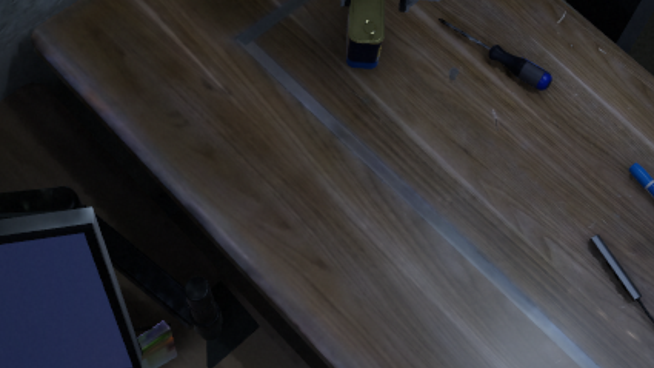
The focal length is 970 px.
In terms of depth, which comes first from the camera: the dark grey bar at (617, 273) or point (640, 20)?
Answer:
the dark grey bar at (617, 273)
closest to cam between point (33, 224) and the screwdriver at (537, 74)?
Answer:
point (33, 224)
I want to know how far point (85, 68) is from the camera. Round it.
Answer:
approximately 1.5 meters
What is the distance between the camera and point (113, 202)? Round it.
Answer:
approximately 1.6 meters
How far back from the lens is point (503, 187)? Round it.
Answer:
approximately 1.5 meters
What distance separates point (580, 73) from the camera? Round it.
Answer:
approximately 1.6 meters
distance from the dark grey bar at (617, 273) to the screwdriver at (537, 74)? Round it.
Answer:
approximately 0.3 meters
